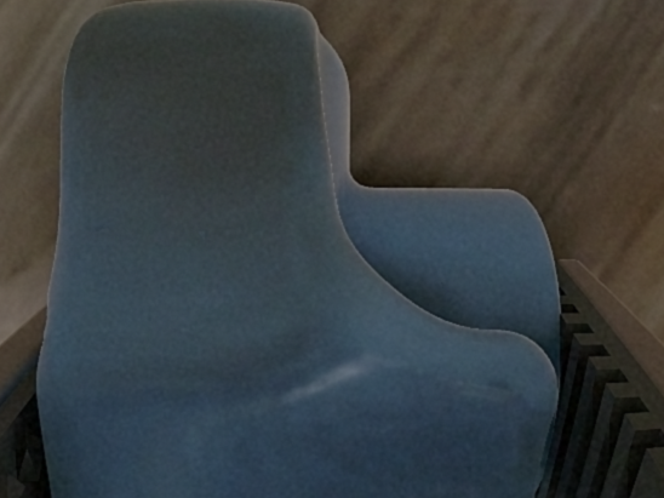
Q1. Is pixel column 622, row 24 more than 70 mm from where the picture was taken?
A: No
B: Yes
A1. B

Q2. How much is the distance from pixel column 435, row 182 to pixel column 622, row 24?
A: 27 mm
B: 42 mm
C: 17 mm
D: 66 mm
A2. B

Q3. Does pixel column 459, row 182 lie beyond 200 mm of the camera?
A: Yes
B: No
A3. B

